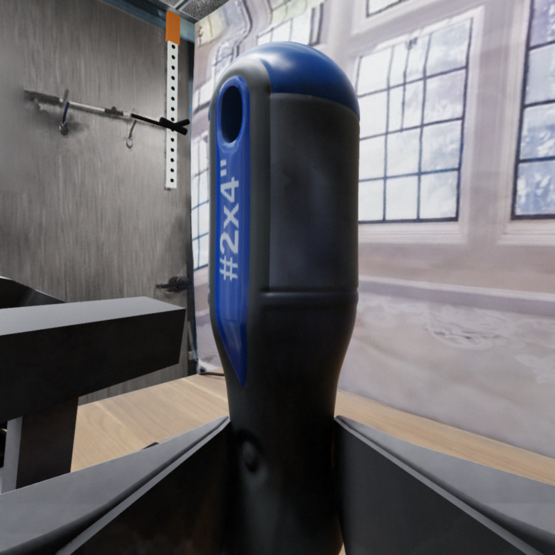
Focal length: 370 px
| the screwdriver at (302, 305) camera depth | 67 mm |
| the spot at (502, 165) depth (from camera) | 468 mm |
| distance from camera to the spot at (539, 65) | 441 mm |
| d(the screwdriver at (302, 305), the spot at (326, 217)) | 17 mm |
